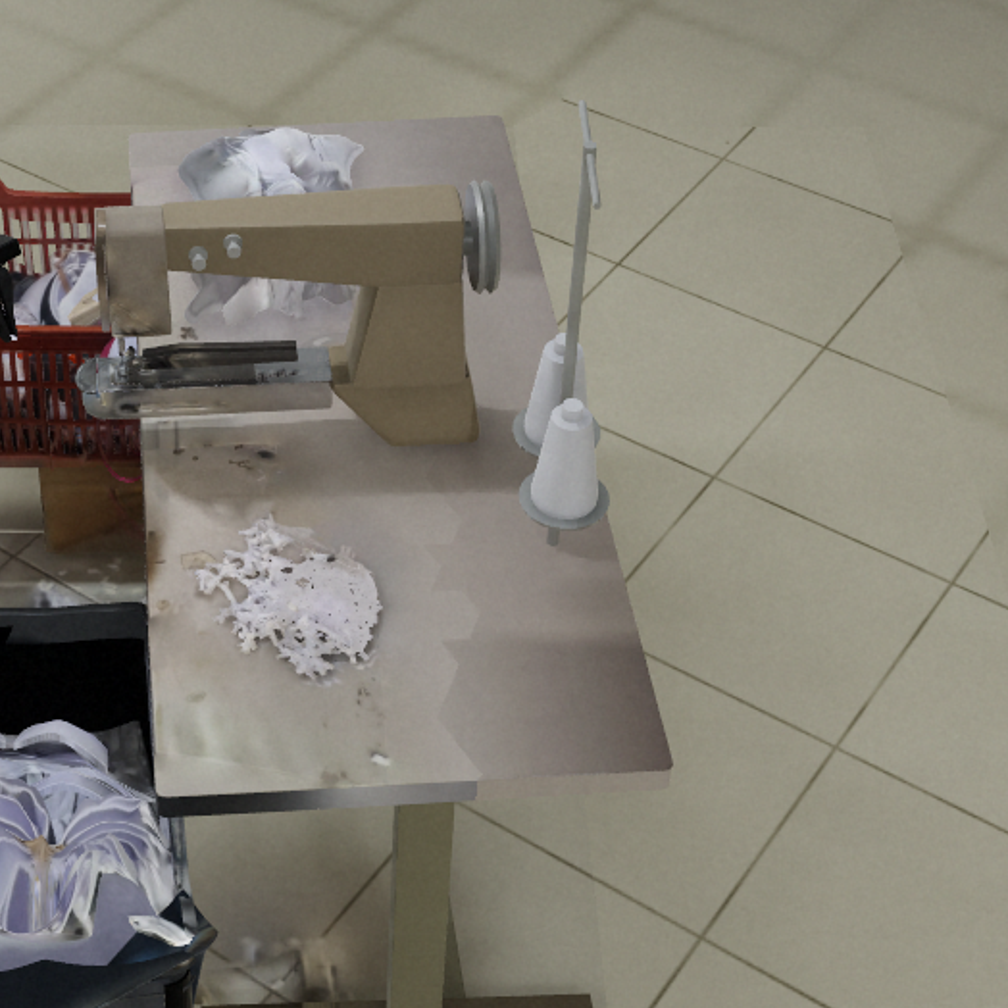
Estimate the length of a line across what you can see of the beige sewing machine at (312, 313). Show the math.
Physical size ~ 42.2 cm
Edge pixels: (100, 313), (463, 313)
Size in the image = 463 - 100 = 363 px
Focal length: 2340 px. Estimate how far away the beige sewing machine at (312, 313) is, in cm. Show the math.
Distance from the camera = focal length * physical size / size in the image = 2340 * 42.2 / 363 = 272.0 cm
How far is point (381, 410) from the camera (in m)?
2.805
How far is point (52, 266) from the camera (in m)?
3.661
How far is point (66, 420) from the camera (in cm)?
345.1
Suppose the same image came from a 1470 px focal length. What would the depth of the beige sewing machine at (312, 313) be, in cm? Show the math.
Distance from the camera = focal length * physical size / size in the image = 1470 * 42.2 / 363 = 170.9 cm
